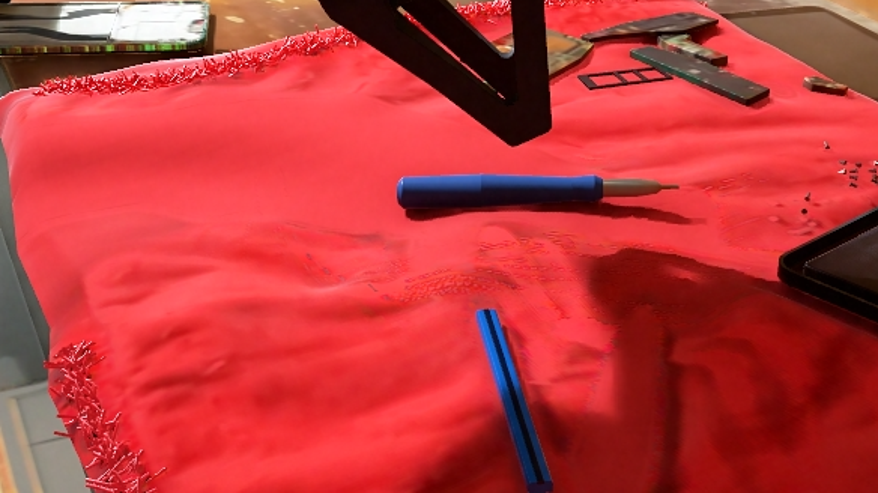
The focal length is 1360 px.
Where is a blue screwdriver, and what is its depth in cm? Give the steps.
Position in the image: (423, 187)
Edge pixels: (396, 191), (660, 191)
Size in pixels = 660 - 396 = 264 px
Real size: about 9.3 cm
Distance from the camera = focal length * real size / size in pixels = 1360 * 9.3 / 264 = 47.9 cm
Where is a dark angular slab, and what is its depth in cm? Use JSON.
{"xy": [665, 21], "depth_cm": 64.3}
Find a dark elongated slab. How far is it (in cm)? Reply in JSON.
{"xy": [729, 89], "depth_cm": 57.4}
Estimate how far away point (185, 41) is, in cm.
66.7
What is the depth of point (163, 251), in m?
0.448
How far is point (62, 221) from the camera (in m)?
0.474
